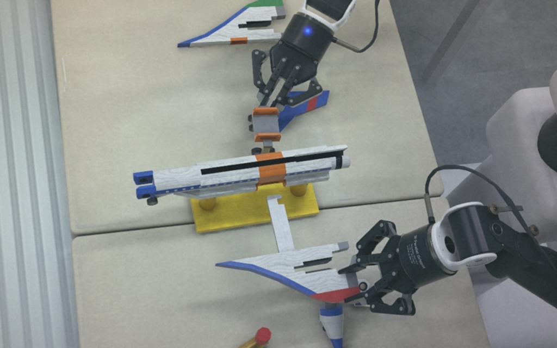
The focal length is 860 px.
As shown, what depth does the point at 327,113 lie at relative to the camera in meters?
1.469

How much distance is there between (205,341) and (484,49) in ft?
5.723

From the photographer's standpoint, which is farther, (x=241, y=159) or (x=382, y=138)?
(x=382, y=138)

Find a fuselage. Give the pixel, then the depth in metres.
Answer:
(310,163), 1.271 metres

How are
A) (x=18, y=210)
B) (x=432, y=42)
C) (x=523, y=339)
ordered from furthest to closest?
1. (x=432, y=42)
2. (x=523, y=339)
3. (x=18, y=210)

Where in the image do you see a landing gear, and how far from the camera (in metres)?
(266, 126), 1.354 metres

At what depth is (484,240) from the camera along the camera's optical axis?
1.087 metres

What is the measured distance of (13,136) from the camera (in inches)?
55.22

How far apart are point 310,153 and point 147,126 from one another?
294 mm

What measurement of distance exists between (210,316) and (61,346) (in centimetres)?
22.6

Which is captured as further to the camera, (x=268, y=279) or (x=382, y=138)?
(x=382, y=138)

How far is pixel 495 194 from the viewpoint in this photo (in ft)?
5.257

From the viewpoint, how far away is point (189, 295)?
129.9cm

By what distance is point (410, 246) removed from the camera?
1.132 meters

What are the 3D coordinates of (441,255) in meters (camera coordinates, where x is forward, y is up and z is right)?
(1.106, -0.105, 0.210)

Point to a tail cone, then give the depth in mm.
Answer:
(332, 321), 1282 mm

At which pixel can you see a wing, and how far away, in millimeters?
(270,268), 1229 millimeters

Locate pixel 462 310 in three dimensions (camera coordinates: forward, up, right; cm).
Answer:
(136.5, -21.8, 29.2)

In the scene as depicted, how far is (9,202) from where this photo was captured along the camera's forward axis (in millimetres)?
1356

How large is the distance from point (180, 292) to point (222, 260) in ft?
0.271

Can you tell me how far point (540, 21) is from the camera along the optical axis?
279.3 centimetres
